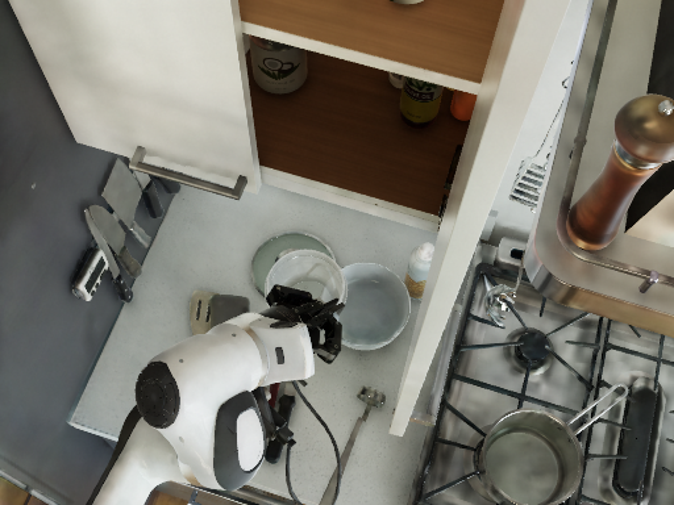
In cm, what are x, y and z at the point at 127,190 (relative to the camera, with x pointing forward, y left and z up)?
(151.1, 38.1, 11.3)

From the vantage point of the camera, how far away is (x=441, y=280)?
64.4 cm

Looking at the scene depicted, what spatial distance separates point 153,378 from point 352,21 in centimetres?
45.1

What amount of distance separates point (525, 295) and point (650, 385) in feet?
0.985

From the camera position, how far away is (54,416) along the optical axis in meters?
1.541

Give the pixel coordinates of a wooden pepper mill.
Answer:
[620, 171]

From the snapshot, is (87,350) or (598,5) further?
(87,350)

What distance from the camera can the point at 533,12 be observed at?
1.224 feet

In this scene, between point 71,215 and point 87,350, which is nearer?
point 71,215

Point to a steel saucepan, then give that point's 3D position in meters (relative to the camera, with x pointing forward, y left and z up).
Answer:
[545,464], at (1.533, -0.384, -0.391)

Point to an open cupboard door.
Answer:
[510, 100]

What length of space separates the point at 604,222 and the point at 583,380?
2.804 feet

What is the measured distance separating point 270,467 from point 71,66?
835 millimetres

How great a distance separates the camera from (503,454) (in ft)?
5.052

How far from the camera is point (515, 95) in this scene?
0.427m

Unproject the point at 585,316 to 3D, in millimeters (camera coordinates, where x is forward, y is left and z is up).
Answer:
(1667, -496, -128)

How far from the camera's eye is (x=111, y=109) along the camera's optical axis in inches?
45.66

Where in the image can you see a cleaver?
[127, 188]

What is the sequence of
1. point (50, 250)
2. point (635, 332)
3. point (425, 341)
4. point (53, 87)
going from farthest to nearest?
1. point (635, 332)
2. point (50, 250)
3. point (53, 87)
4. point (425, 341)

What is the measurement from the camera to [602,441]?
64.30 inches

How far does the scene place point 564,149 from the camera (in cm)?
93.1
